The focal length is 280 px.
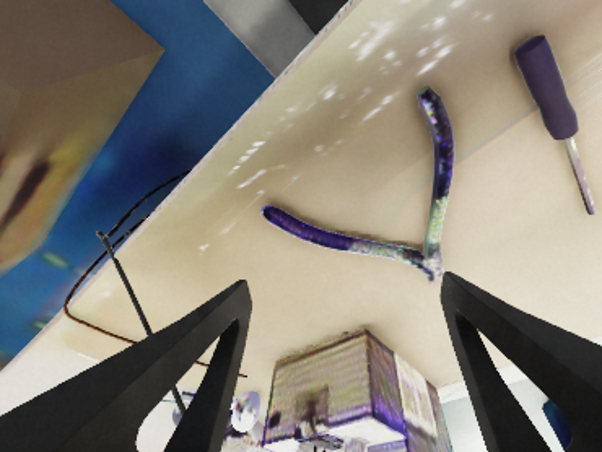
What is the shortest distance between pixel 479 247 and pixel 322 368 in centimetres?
17.7

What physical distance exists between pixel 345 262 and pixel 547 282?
0.557 ft

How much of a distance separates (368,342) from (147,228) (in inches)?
8.02

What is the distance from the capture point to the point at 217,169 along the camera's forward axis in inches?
6.96

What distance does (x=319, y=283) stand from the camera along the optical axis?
23.7cm

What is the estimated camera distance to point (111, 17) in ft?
2.402

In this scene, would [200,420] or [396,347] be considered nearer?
[200,420]

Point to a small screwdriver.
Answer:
(549, 77)

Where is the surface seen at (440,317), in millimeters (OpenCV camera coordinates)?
(133, 86, 255)

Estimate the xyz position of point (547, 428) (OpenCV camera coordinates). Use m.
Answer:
(0.400, 0.324, 0.423)

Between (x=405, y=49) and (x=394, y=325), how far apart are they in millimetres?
235

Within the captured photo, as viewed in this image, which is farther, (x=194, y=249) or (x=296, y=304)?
(x=296, y=304)

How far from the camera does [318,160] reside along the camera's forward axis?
0.165 metres

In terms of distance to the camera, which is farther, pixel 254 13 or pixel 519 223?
pixel 254 13

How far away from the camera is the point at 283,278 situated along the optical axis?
0.237 meters

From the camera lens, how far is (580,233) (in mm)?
179

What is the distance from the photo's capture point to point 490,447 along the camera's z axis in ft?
0.256

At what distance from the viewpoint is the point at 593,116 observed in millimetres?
130
